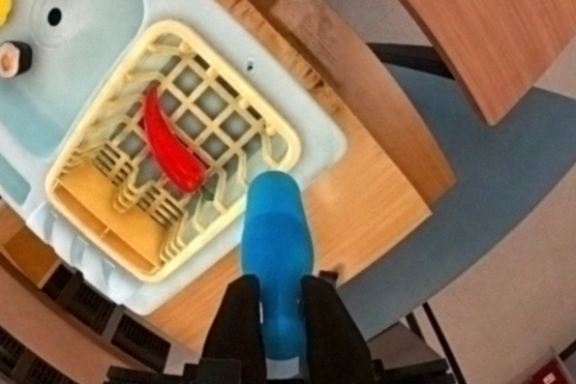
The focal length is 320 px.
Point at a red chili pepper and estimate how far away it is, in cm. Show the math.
Pixel: (156, 130)
Edge pixels: (156, 160), (182, 143)
Apparent span = sqrt((182 - 156)^2 + (160 - 143)^2) = 31 px
Physical span: about 2.5 cm
Depth = focal length * physical span / apparent span = 320 * 2.5 / 31 = 25.8 cm
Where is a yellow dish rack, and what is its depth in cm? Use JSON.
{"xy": [121, 228], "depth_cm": 24.8}
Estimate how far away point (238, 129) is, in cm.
27.0
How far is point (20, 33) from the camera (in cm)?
23.9
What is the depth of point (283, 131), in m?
0.21
